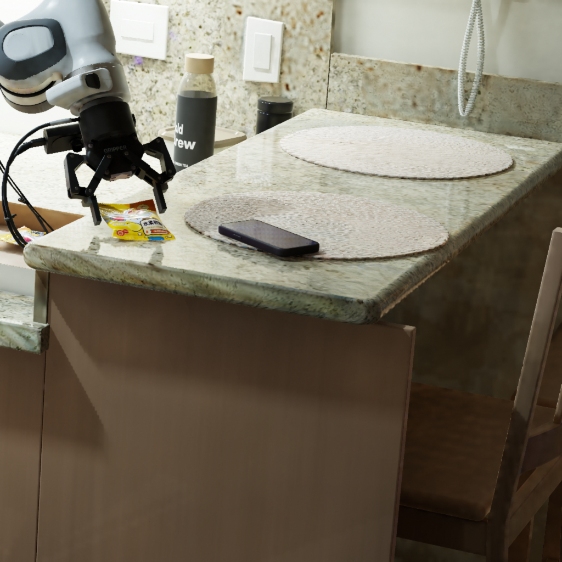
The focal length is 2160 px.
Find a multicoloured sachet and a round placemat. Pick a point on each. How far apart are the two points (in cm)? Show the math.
Multicoloured sachet: pixel (142, 223), depth ≈ 299.0 cm
Round placemat: pixel (360, 218), depth ≈ 316.3 cm
Difference across the image ≈ 30.9 cm
Depth difference = 316.3 - 299.0 = 17.3 cm
Total distance = √(difference across the image² + depth difference²) = √(30.9² + 17.3²) = 35.4 cm
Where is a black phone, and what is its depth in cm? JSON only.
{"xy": [283, 245], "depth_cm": 293.5}
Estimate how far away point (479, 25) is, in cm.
383.2
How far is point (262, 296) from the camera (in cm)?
280.9
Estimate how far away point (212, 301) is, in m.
2.86
